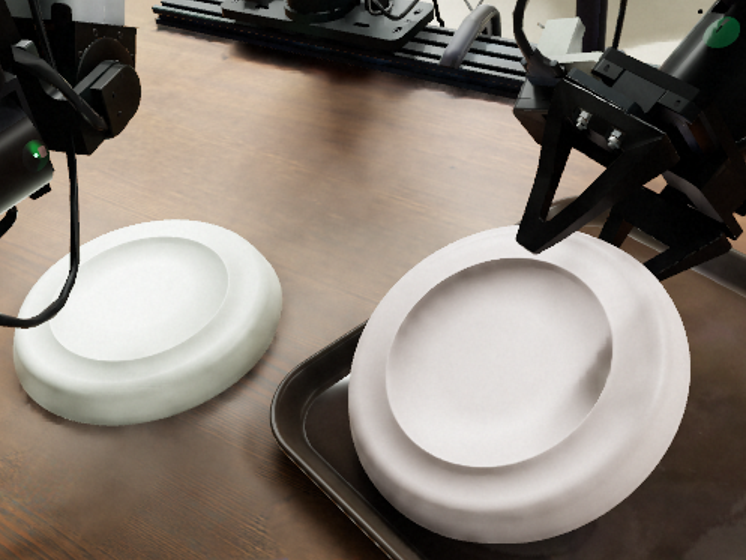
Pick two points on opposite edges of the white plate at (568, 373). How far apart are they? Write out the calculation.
Real size ≈ 17.4 cm
Opposite edges: (349, 384), (688, 384)
Apparent size = 688 − 349 = 339 px
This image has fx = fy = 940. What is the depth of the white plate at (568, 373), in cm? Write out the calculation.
Depth = focal length × real size / apparent size = 940 × 17.4 / 339 = 48.2 cm
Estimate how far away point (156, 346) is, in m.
0.587
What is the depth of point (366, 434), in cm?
50.2
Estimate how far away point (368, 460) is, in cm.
49.9
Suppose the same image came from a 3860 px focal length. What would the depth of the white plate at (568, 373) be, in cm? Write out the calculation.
Depth = focal length × real size / apparent size = 3860 × 17.4 / 339 = 198.1 cm
